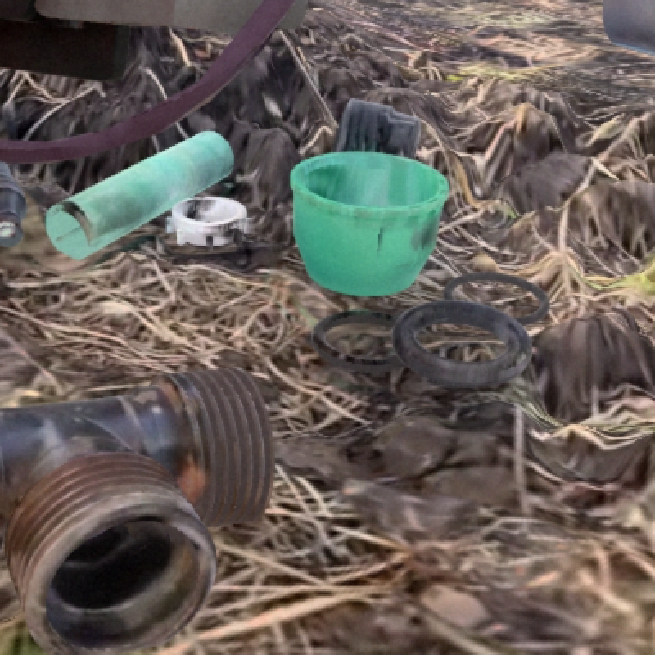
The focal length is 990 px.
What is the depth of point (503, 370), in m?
0.357
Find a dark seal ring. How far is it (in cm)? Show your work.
Location: (500, 329)
Endpoints: (393, 343), (531, 343)
Apparent span = 531 − 393 = 138 px
True span ≈ 5.2 cm
Distance = focal length × true span ÷ apparent span = 990 × 5.2 ÷ 138 = 37.3 cm
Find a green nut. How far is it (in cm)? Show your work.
Location: (349, 208)
Endpoints: (293, 223), (440, 223)
Apparent span = 440 − 293 = 147 px
True span ≈ 6.3 cm
Distance = focal length × true span ÷ apparent span = 990 × 6.3 ÷ 147 = 42.4 cm
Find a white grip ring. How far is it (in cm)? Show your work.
Location: (185, 228)
Endpoints: (167, 223), (252, 223)
Apparent span = 252 − 167 = 85 px
True span ≈ 4.0 cm
Distance = focal length × true span ÷ apparent span = 990 × 4.0 ÷ 85 = 46.6 cm
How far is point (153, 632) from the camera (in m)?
0.229
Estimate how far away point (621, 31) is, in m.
0.265
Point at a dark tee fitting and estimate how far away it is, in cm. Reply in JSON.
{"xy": [113, 529], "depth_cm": 25.4}
